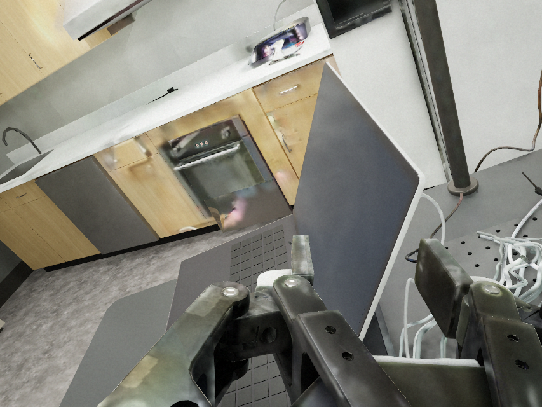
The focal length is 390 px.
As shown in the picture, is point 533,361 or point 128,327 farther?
point 128,327

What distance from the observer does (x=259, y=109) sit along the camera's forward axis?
202.8 centimetres

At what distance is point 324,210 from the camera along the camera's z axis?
43.9 cm

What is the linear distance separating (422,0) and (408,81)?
119.6 centimetres

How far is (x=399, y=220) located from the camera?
0.251 metres

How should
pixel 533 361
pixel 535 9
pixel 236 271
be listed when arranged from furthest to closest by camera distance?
pixel 535 9
pixel 236 271
pixel 533 361

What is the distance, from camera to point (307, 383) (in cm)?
9.8

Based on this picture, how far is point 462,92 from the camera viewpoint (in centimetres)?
162.8

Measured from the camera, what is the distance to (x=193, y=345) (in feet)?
0.306

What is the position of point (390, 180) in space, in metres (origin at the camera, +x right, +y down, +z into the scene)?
(0.083, -0.016, 0.271)

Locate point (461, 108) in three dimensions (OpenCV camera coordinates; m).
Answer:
(0.814, -0.405, 1.669)

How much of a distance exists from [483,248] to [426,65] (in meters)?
1.245

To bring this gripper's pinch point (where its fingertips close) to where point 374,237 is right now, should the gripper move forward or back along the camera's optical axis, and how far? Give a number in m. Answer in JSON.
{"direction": "forward", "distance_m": 0.120}

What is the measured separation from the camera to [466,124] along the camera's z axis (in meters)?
1.708

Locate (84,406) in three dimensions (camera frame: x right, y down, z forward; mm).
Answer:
(-334, 362, 698)

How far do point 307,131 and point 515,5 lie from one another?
100.2 centimetres

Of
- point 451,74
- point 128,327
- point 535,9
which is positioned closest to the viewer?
point 128,327

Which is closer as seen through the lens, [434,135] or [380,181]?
[380,181]

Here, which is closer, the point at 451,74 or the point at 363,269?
the point at 363,269

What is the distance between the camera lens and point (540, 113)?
0.714 metres

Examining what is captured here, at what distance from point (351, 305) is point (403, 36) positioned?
1.504 meters

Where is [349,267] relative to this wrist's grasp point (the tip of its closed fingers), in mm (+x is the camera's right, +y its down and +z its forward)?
(29, 32, 168)

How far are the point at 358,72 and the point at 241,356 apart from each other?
1.709m

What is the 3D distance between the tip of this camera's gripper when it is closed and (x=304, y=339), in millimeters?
82

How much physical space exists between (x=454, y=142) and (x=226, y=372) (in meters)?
0.635

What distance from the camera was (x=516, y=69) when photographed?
5.024 feet

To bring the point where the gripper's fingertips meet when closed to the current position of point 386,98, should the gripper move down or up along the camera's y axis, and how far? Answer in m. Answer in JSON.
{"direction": "up", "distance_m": 0.481}
